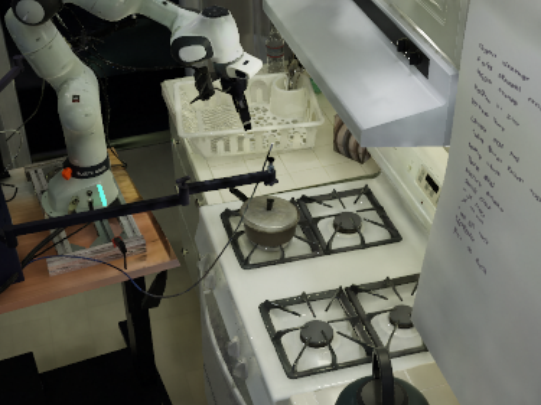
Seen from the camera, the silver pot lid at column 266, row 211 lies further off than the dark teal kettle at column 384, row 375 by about 0.61 m.
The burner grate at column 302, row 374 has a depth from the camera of 2.02 m.
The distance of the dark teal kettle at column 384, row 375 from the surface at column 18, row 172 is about 1.51 m.
